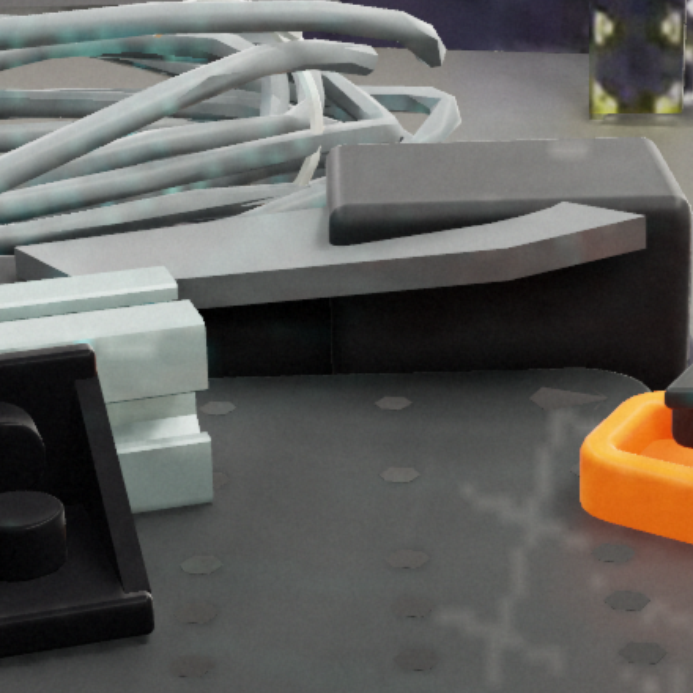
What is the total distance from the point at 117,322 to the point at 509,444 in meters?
0.06

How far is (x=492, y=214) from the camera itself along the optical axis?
32.6cm

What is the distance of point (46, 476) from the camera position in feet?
0.90

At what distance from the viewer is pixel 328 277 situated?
32.3cm

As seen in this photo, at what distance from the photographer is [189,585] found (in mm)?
269

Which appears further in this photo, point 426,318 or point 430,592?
point 426,318

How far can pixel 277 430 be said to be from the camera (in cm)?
31.3

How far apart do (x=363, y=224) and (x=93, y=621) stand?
0.09 meters

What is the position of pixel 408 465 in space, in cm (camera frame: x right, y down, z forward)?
(0.8, 1.6, 30.1)

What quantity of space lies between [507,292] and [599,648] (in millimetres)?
88

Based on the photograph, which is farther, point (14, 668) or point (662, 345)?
point (662, 345)

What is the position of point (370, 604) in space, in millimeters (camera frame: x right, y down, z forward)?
(3, 30, 263)

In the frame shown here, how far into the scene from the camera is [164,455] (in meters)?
0.29

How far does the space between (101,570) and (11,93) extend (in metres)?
0.18

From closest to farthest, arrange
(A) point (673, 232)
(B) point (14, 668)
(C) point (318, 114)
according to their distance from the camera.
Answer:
(B) point (14, 668)
(A) point (673, 232)
(C) point (318, 114)

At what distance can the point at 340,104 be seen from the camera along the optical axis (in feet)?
1.43

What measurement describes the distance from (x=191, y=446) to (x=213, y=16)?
11.1cm

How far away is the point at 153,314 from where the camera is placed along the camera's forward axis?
284 mm

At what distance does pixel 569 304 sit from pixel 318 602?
0.276ft

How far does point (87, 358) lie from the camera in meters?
0.27

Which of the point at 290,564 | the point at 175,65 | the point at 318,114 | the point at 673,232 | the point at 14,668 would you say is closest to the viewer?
the point at 14,668

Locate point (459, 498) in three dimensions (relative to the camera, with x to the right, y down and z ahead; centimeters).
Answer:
(1.5, 2.0, 29.1)

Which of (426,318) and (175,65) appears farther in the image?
(175,65)
